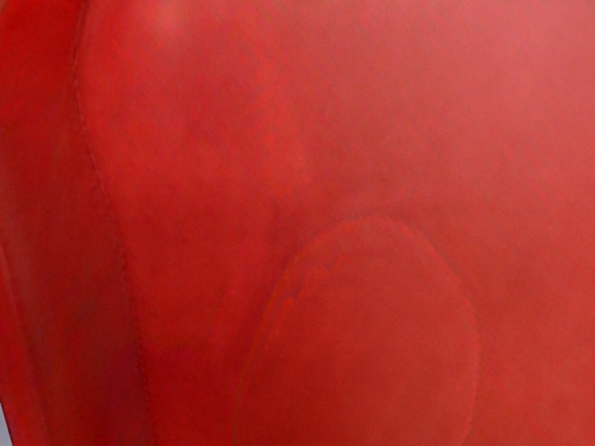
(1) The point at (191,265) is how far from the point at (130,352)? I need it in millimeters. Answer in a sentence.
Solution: The segment joining the point at (130,352) and the point at (191,265) has a length of 23 mm.
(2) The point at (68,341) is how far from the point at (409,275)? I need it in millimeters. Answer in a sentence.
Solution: The segment joining the point at (409,275) and the point at (68,341) has a length of 69 mm.
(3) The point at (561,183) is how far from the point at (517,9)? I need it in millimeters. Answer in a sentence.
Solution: The segment joining the point at (517,9) and the point at (561,183) has a length of 34 mm.
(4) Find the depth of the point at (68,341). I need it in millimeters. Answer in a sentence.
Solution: The distance from the camera to the point at (68,341) comes out to 138 mm.
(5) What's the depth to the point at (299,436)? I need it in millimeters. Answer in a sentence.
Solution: The point at (299,436) sits 151 mm from the camera.
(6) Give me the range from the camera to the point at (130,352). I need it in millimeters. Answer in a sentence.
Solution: The point at (130,352) is at a depth of 147 mm.
